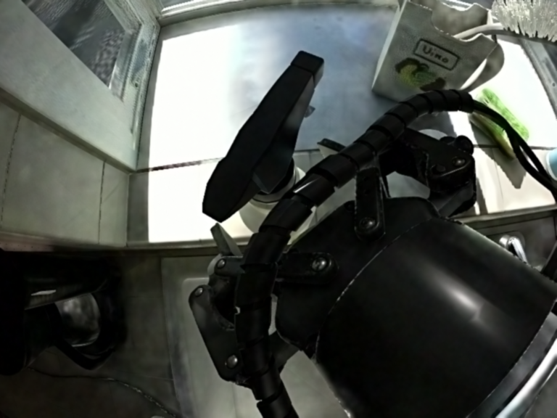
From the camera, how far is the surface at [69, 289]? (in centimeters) 29.1
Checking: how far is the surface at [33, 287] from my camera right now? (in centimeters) 22.1
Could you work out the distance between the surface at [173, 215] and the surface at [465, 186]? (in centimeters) 34.5
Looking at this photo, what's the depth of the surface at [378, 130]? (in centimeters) 11.0
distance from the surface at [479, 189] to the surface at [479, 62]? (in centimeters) 19.6
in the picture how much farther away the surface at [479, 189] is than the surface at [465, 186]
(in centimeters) 23.6
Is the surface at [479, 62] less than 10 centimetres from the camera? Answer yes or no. no
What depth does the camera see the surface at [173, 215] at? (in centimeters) 36.1
